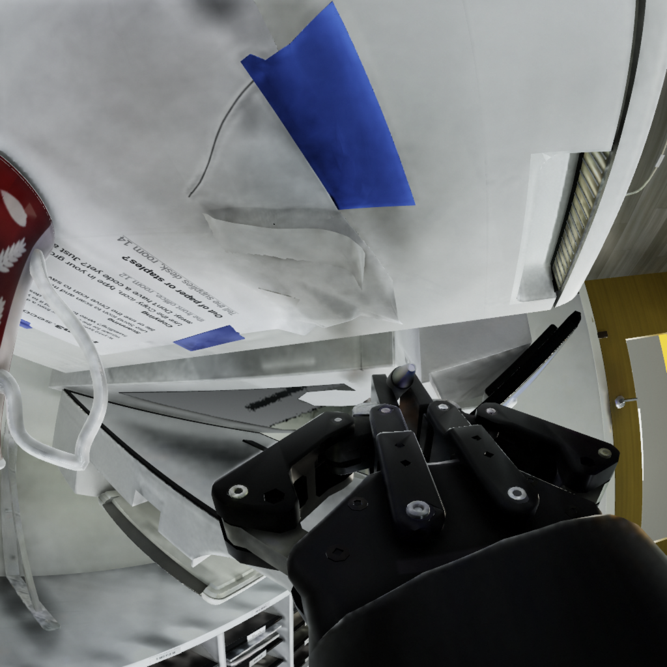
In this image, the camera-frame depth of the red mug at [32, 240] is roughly 83 millimetres.
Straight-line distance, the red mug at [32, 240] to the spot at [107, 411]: 408 millimetres.
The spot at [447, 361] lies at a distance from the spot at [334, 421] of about 255 millimetres.
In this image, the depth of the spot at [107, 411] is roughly 399 millimetres.
